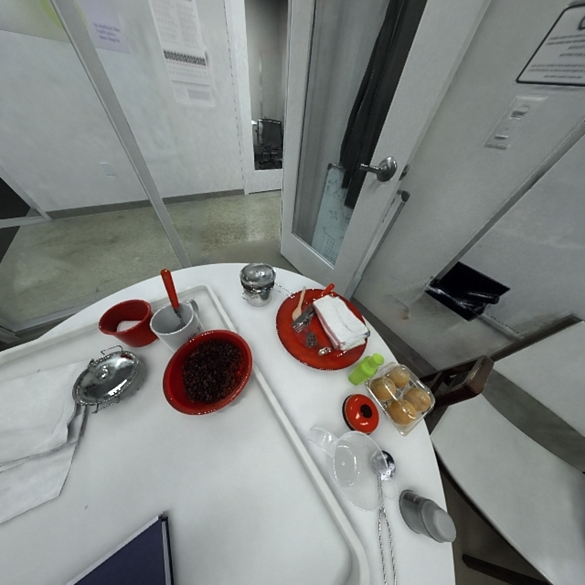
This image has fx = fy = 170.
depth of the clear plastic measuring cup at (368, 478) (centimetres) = 28.1
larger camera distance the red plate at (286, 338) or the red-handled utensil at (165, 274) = red plate
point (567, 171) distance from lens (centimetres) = 51.6
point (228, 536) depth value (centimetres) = 24.7
